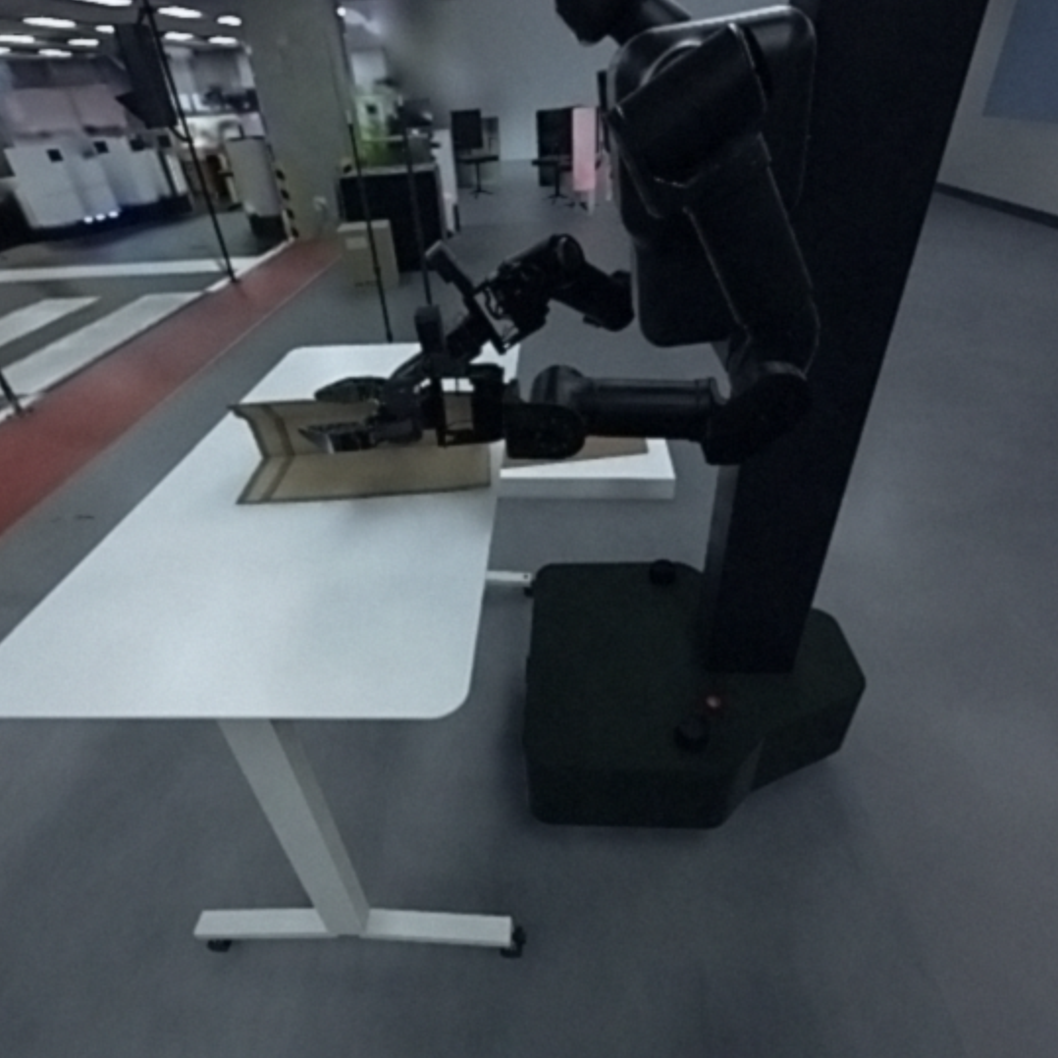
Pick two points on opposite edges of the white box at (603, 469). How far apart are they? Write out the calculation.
Physical span ~ 62.1 cm
Opposite edges: (512, 469), (672, 469)
Apparent span = 672 - 512 = 160 px
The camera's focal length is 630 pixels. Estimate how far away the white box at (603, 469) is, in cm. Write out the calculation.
Depth = focal length * physical span / apparent span = 630 * 62.1 / 160 = 244.5 cm
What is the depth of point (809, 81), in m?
0.690
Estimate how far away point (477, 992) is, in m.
1.143
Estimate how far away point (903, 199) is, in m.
0.784
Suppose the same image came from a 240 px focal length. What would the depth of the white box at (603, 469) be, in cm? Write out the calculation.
Depth = focal length * physical span / apparent span = 240 * 62.1 / 160 = 93.2 cm
